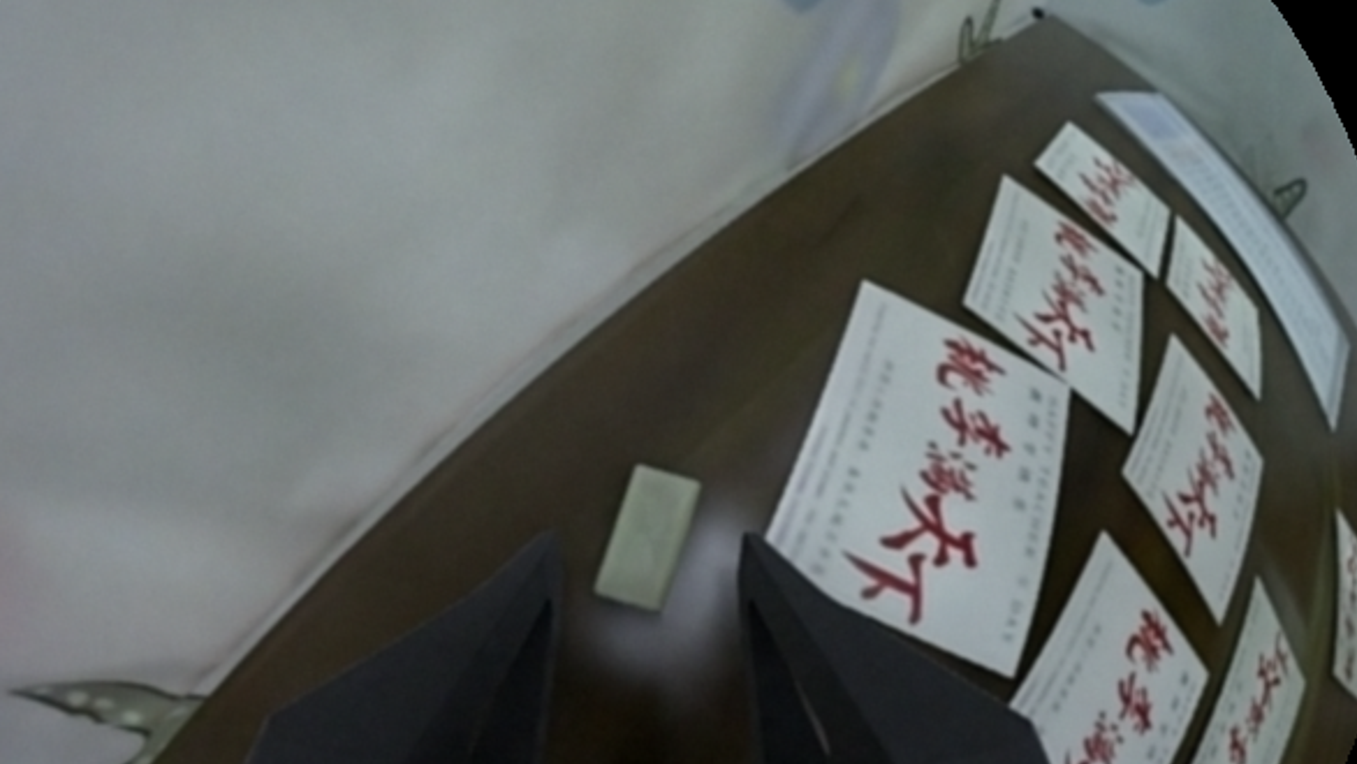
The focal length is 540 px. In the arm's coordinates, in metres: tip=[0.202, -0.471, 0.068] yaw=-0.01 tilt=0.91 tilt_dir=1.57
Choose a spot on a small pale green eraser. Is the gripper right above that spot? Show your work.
Small pale green eraser: pixel (642, 535)
Going straight down, the gripper lands at: (650, 565)
Offset right in the picture ≈ -0.002 m
Offset up in the picture ≈ 0.008 m
Picture right, in the arm's axes = (cos(yaw), sin(yaw)) = (cos(-0.01), sin(-0.01)) = (1.000, -0.010)
Picture up, in the arm's axes = (-sin(yaw), cos(yaw)) = (0.010, 1.000)
Move = offset right × picture right + offset up × picture up = -0.002 × (1.000, -0.010) + 0.008 × (0.010, 1.000) = (-0.002, 0.008) m
New position = tip + move = (0.202, -0.471) + (-0.002, 0.008) = (0.200, -0.463) m
Length of the move = √((-0.002)² + 0.008²) = 0.008 m
Lined up (within 0.02 m)? 0.008 < 0.02, so yes
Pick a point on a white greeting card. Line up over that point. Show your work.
White greeting card: pixel (1029, 288)
Going straight down, the gripper lands at: (650, 565)
Offset right in the picture ≈ 0.155 m
Offset up in the picture ≈ 0.105 m
Picture right, in the arm's axes = (cos(yaw), sin(yaw)) = (cos(-0.01), sin(-0.01)) = (1.000, -0.010)
Picture up, in the arm's axes = (-sin(yaw), cos(yaw)) = (0.010, 1.000)
Move = offset right × picture right + offset up × picture up = 0.155 × (1.000, -0.010) + 0.105 × (0.010, 1.000) = (0.156, 0.103) m
New position = tip + move = (0.202, -0.471) + (0.156, 0.103) = (0.358, -0.368) m
Length of the move = √(0.156² + 0.103²) = 0.187 m
Lined up already (within 0.02 m)? 0.187 ≥ 0.02, so no
